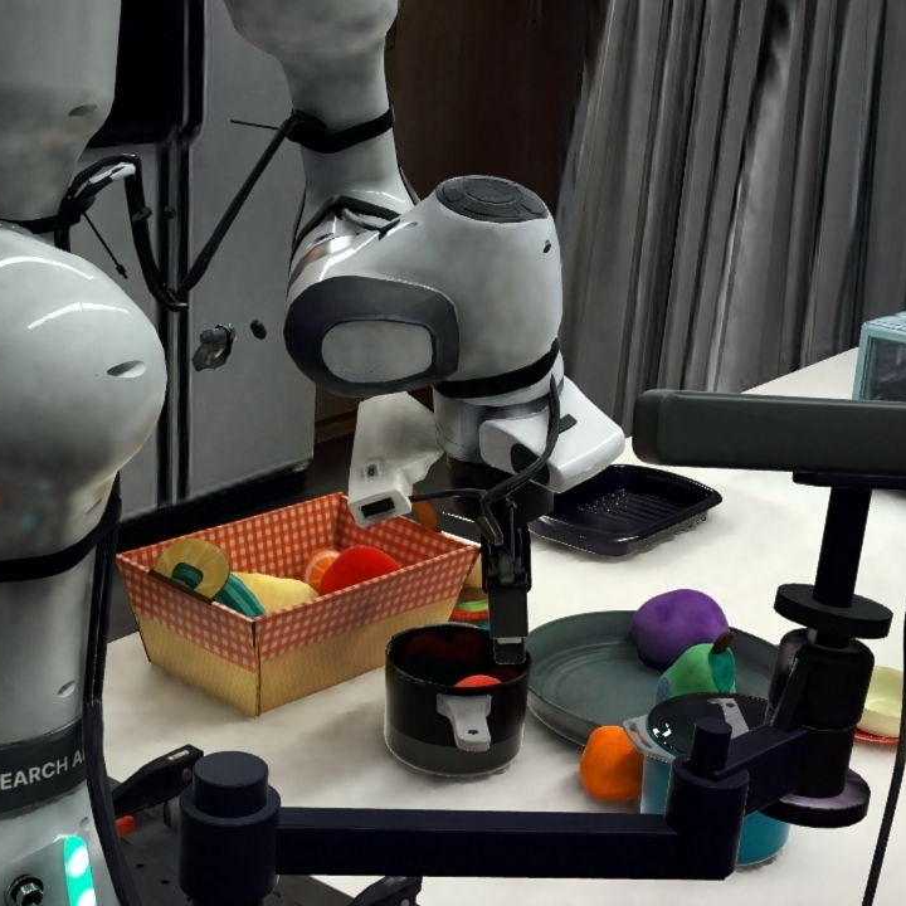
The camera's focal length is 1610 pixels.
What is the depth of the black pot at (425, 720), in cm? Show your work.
Real size ~ 10.8 cm
Edge pixels: (385, 697), (527, 700)
Size in pixels = sqrt((527 - 385)**2 + (700 - 697)**2) = 142 px
Depth = focal length * real size / size in pixels = 1610 * 10.8 / 142 = 122.5 cm
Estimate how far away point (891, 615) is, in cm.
64.7
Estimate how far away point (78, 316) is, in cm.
68.6
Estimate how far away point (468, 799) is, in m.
1.19
